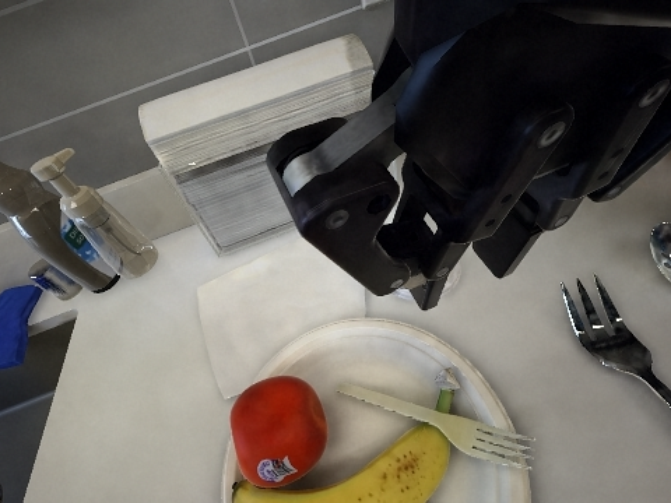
Find the depth of the spot at (586, 41).
A: 0.8 inches B: 2.6 inches C: 1.8 inches D: 1.2 inches
B: 2.6 inches
Which has the lower depth value, the beige plastic fork at (466, 431) or the dish soap bottle at (41, 215)?
A: the beige plastic fork B: the dish soap bottle
A: the beige plastic fork
Which of these two is further from the camera: the clear soap dispenser at (108, 224), the silver fork at (639, 358)?
A: the clear soap dispenser B: the silver fork
A: the clear soap dispenser
Quick one: depth of the red apple at (260, 417)?
A: 6.2 inches B: 9.2 inches
B: 9.2 inches
